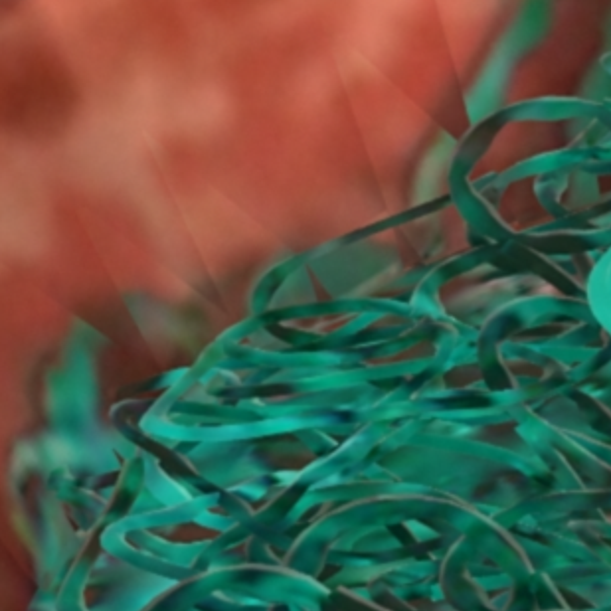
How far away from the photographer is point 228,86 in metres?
0.620

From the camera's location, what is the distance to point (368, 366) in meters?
0.563

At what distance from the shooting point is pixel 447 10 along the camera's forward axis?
0.636 m

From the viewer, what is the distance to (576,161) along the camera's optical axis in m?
0.610

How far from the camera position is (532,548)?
548mm

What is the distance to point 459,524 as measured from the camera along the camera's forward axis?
1.654 ft

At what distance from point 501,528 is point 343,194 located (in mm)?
135

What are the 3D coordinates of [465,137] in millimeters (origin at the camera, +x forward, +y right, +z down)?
(594, 24, -25)

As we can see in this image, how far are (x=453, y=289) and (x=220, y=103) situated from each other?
4.7 centimetres

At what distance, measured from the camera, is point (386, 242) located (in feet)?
2.073

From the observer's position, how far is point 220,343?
1.866 feet

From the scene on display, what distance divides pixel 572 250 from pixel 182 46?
76 millimetres

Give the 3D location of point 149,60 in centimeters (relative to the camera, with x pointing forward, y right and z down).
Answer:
(60.9, -2.4, -3.8)

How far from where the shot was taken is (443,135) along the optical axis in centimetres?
63.6

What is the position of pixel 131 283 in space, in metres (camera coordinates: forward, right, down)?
(0.598, -0.026, -0.003)

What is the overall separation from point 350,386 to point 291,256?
29mm
